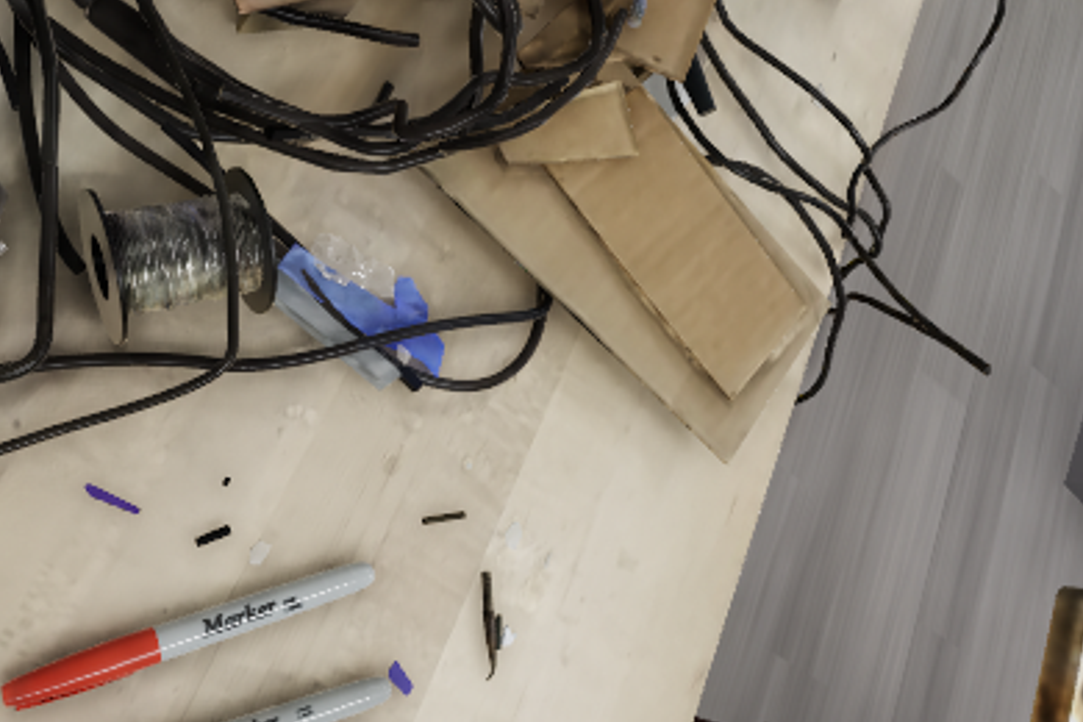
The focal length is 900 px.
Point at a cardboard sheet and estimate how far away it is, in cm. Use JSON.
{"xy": [731, 301], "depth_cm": 42.8}
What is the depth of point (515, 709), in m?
0.386
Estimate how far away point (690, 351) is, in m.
0.420
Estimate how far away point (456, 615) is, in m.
0.381
